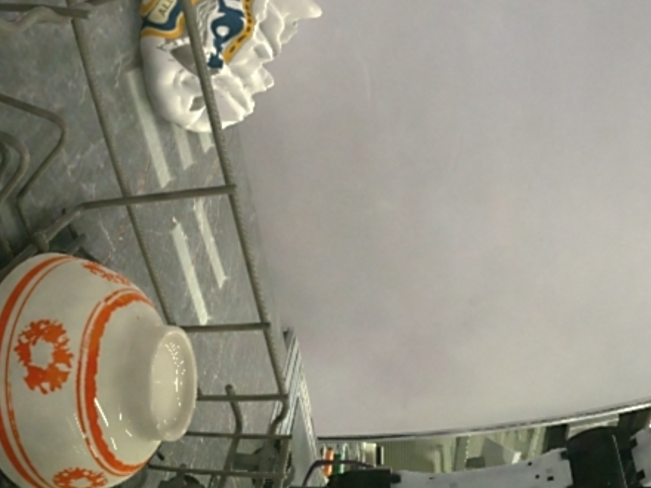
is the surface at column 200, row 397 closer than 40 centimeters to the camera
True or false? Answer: true
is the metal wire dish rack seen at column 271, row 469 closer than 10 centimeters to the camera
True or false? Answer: false
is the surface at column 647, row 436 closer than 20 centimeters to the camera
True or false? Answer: false
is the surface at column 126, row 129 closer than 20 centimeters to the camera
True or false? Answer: false
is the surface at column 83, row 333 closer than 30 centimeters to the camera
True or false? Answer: true
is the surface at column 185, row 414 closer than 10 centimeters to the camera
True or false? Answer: false
